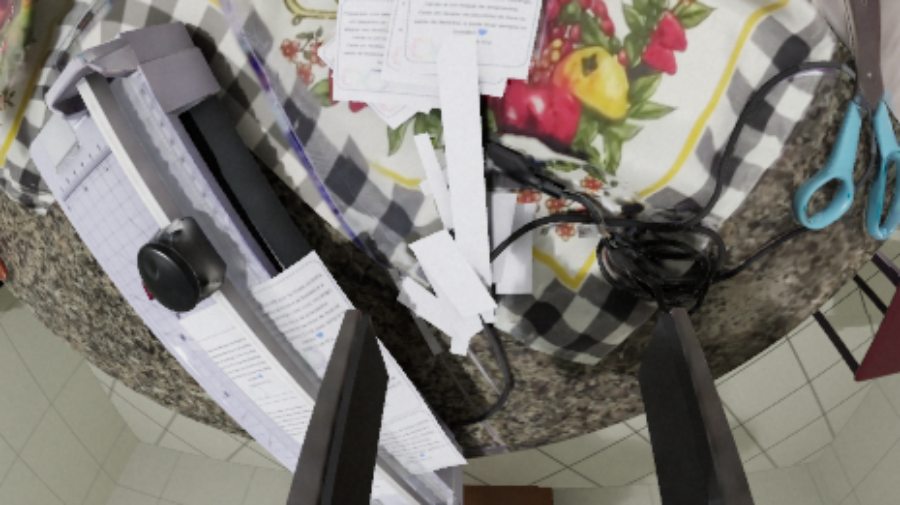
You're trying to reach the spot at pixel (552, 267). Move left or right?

right

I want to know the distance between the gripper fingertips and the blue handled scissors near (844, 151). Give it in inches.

about 9.8 in

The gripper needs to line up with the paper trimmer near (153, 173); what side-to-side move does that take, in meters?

left 0.166 m

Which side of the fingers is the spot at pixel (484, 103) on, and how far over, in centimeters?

left 1.2 cm

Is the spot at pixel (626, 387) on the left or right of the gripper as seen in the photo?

right

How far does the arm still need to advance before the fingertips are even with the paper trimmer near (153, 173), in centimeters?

about 8.1 cm

